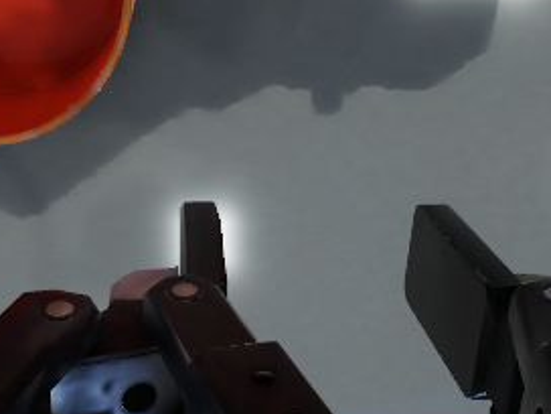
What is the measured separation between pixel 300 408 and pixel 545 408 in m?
0.031

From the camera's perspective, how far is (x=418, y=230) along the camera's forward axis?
0.169m

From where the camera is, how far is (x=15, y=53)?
205 millimetres

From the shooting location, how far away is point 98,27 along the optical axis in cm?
20.4

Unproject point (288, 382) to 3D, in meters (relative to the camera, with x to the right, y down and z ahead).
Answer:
(0.001, 0.020, 0.095)

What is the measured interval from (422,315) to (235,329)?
0.064m

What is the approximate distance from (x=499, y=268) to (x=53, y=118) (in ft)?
0.325

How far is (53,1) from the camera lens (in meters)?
0.201

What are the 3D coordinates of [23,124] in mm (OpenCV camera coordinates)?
(-59, -19, 184)

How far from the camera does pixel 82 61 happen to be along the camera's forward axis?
0.682ft

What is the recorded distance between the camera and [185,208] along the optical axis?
0.520 ft

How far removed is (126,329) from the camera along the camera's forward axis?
120 millimetres

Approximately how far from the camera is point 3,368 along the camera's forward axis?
9.9 cm

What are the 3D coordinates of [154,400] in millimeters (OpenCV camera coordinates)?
(-18, 29, 120)

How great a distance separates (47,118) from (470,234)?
95mm

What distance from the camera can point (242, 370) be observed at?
0.096 metres
